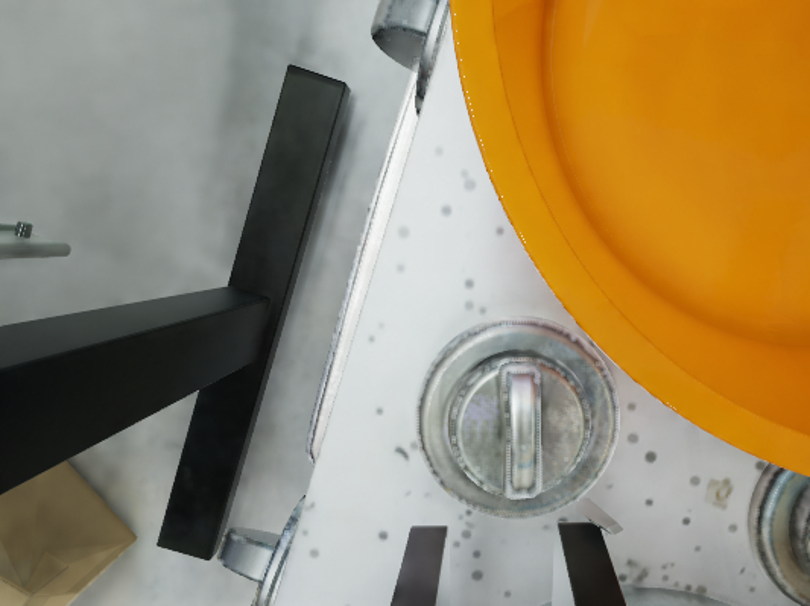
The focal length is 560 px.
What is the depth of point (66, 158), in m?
0.689
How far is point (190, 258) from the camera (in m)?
0.704
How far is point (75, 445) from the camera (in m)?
0.361
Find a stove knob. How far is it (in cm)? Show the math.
Pixel: (520, 400)
Edges: (466, 475), (571, 370)
Apparent size = √((571 − 466)² + (475 − 370)²) = 148 px
Real size ≈ 3.7 cm
Distance from the camera = focal length × real size / apparent size = 560 × 3.7 / 148 = 14.0 cm
